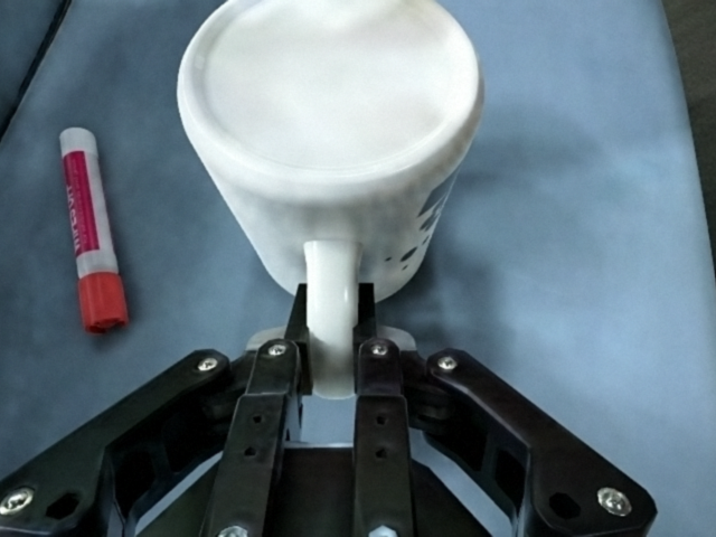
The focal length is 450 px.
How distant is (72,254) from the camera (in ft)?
0.755

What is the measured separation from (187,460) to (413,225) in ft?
0.320

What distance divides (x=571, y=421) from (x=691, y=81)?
1186 millimetres

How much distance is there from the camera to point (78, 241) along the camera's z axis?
0.218 meters

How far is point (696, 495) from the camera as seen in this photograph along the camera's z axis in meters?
0.188

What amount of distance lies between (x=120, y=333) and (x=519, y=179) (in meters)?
0.218

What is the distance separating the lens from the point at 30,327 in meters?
0.217

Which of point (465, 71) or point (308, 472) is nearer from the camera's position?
point (308, 472)

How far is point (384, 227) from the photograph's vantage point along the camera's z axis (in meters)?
0.140

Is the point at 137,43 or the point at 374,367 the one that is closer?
the point at 374,367

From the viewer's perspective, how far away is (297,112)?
131 millimetres

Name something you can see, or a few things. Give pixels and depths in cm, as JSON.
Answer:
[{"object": "marker", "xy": [90, 229], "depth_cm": 22.0}]

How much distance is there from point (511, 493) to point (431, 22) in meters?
0.143

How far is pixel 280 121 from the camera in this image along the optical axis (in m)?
0.130

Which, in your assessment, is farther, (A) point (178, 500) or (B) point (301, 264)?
(B) point (301, 264)

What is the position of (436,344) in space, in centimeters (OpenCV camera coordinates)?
(3.7, 3.6, 21.0)

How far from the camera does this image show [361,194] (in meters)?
0.121

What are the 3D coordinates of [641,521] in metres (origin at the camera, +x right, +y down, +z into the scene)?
(0.052, 0.046, 0.081)
